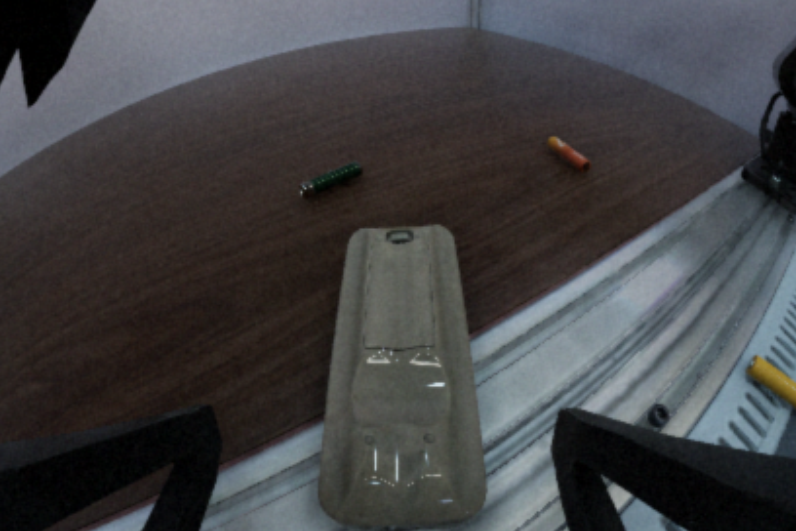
2 inches of clearance, enough for the remote control battery cover? Yes or no?
=> Yes.
Which one is deeper in the image, the remote control battery cover or the beige remote control located at (373, 467)?
=> Looks like the remote control battery cover.
What is the distance between the camera and the green battery located at (317, 188)?
=> The green battery located at (317, 188) sits about 9.1 inches away.
